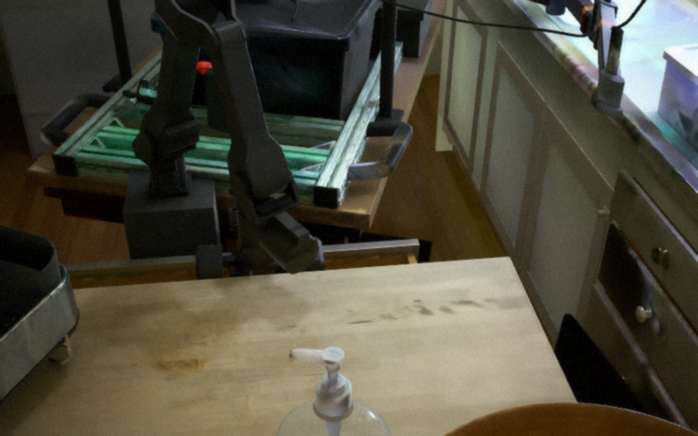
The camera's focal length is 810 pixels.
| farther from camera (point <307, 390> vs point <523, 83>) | point <523, 83> |
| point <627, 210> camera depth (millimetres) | 1602 |
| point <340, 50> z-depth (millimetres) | 1411 |
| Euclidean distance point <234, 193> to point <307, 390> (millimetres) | 279 |
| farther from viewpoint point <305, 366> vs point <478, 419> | point <305, 366> |
